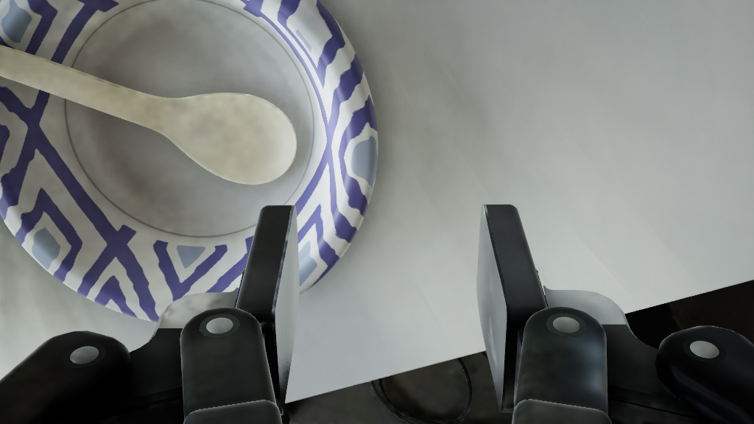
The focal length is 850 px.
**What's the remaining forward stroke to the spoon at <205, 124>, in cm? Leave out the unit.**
16.0

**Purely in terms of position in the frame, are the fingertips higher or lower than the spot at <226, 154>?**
lower

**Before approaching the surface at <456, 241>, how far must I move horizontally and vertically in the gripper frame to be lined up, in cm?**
3.1 to the right, 9.5 down

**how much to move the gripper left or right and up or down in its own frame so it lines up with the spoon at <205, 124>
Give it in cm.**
6.9 to the left, 4.4 down

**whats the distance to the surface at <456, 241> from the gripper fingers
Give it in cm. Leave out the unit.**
18.6

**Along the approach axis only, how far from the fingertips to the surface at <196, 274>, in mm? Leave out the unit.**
141

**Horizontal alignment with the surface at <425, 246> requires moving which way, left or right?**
right

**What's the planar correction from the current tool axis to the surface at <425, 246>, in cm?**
1.8 to the right, 9.9 down

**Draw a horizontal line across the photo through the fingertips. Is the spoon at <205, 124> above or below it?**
above

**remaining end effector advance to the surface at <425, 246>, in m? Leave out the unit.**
0.157

